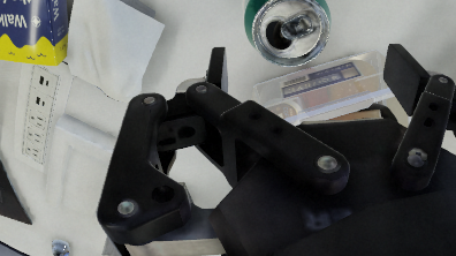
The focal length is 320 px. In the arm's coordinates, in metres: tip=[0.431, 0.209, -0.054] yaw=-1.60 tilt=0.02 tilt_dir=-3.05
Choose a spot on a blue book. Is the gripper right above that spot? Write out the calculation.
Blue book: pixel (1, 12)
Going straight down, the gripper lands at: (293, 20)
Offset right in the image ~ -0.295 m
Offset up in the image ~ 0.005 m
Image right, in the arm's axes = (cos(yaw), sin(yaw)) = (cos(-1.60), sin(-1.60)) = (-0.029, -1.000)
Image up, in the arm's axes = (-sin(yaw), cos(yaw)) = (1.000, -0.029)
Move = offset right * image right + offset up * image up = -0.295 * (-0.029, -1.000) + 0.005 * (1.000, -0.029) = (0.014, 0.295) m
New position = tip + move = (0.431, 0.209) + (0.014, 0.295) = (0.445, 0.504) m
Distance to move = sqrt(0.014**2 + 0.295**2) = 0.295 m
Lined up (within 0.02 m)? 0.295 >= 0.02, so no
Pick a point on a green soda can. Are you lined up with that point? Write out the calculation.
Green soda can: pixel (290, 13)
Going straight down, the gripper lands at: (293, 20)
Offset right in the image ~ -0.002 m
Offset up in the image ~ 0.004 m
Image right, in the arm's axes = (cos(yaw), sin(yaw)) = (cos(-1.60), sin(-1.60)) = (-0.029, -1.000)
Image up, in the arm's axes = (-sin(yaw), cos(yaw)) = (1.000, -0.029)
Move = offset right * image right + offset up * image up = -0.002 * (-0.029, -1.000) + 0.004 * (1.000, -0.029) = (0.004, 0.002) m
New position = tip + move = (0.431, 0.209) + (0.004, 0.002) = (0.435, 0.211) m
Distance to move = sqrt(0.004**2 + 0.002**2) = 0.004 m
Lined up (within 0.02 m)? 0.004 < 0.02, so yes
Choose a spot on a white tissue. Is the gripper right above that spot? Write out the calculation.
White tissue: pixel (120, 27)
Going straight down, the gripper lands at: (293, 20)
Offset right in the image ~ -0.155 m
Offset up in the image ~ -0.030 m
Image right, in the arm's axes = (cos(yaw), sin(yaw)) = (cos(-1.60), sin(-1.60)) = (-0.029, -1.000)
Image up, in the arm's axes = (-sin(yaw), cos(yaw)) = (1.000, -0.029)
Move = offset right * image right + offset up * image up = -0.155 * (-0.029, -1.000) + (-0.030) * (1.000, -0.029) = (-0.026, 0.156) m
New position = tip + move = (0.431, 0.209) + (-0.026, 0.156) = (0.405, 0.365) m
Distance to move = sqrt((-0.026)**2 + 0.156**2) = 0.158 m
Lined up (within 0.02 m)? 0.158 >= 0.02, so no
